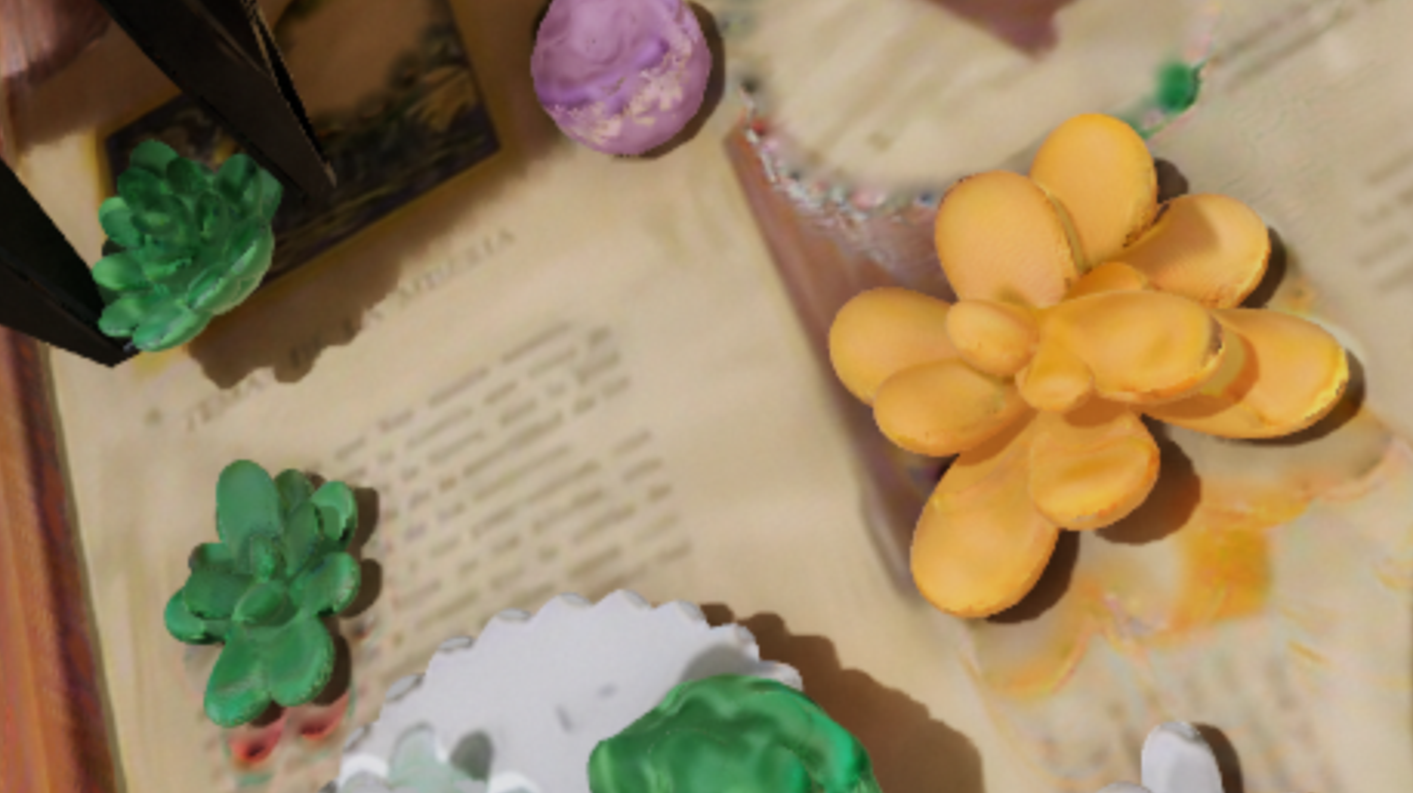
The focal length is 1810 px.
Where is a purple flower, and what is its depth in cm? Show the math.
Position in the image: (612, 53)
Edges: (530, 61), (708, 61)
Size in pixels = 708 - 530 = 178 px
Actual size ≈ 2.5 cm
Distance from the camera = focal length · actual size / size in pixels = 1810 · 2.5 / 178 = 25.4 cm
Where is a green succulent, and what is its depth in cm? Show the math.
Position in the image: (205, 269)
Edges: (167, 348), (197, 160)
Size in pixels = √((197 - 167)² + (348 - 160)²) = 190 px
Actual size ≈ 2.6 cm
Distance from the camera = focal length · actual size / size in pixels = 1810 · 2.6 / 190 = 24.8 cm
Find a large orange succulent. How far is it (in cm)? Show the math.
Position in the image: (1121, 285)
Edges: (897, 445), (1264, 224)
Size in pixels = √((1264 - 897)² + (445 - 224)²) = 428 px
Actual size ≈ 5.0 cm
Distance from the camera = focal length · actual size / size in pixels = 1810 · 5.0 / 428 = 21.1 cm
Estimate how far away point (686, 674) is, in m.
0.196
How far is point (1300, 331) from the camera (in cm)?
20.0
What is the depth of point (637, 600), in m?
0.202
